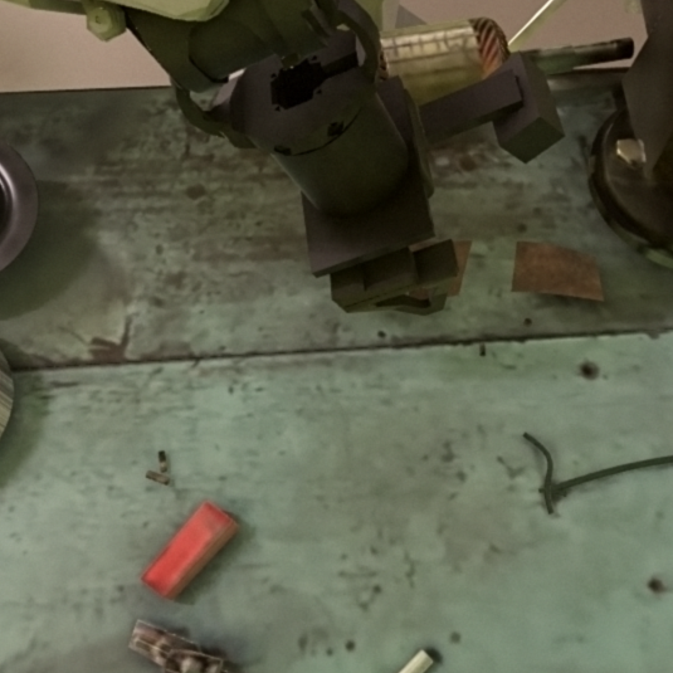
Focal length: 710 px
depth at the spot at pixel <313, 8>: 25.9 cm
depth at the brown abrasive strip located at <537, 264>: 47.4 cm
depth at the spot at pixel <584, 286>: 45.2 cm
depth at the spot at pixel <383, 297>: 37.3 cm
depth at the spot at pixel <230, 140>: 32.3 cm
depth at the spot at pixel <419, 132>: 39.9 cm
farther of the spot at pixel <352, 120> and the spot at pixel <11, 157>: the spot at pixel <11, 157>
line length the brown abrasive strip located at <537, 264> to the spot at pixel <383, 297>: 15.4 cm
